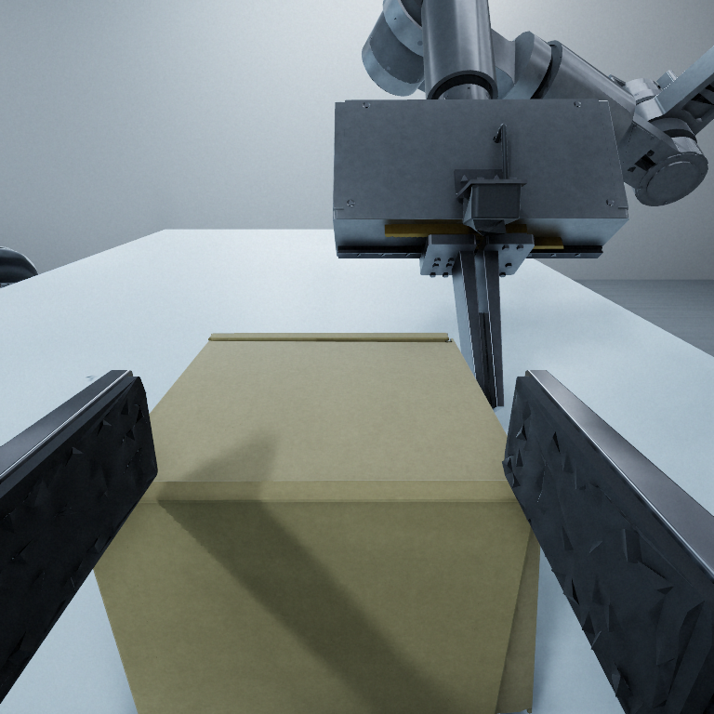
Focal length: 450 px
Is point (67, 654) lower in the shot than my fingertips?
yes
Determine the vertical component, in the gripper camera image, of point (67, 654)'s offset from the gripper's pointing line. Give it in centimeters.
down 10
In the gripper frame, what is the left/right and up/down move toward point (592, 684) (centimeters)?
right 8, down 10
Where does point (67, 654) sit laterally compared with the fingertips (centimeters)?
left 9
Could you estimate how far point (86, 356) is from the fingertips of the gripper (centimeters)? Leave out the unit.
36
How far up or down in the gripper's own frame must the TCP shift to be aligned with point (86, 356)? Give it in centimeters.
down 9
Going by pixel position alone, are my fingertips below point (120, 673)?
no
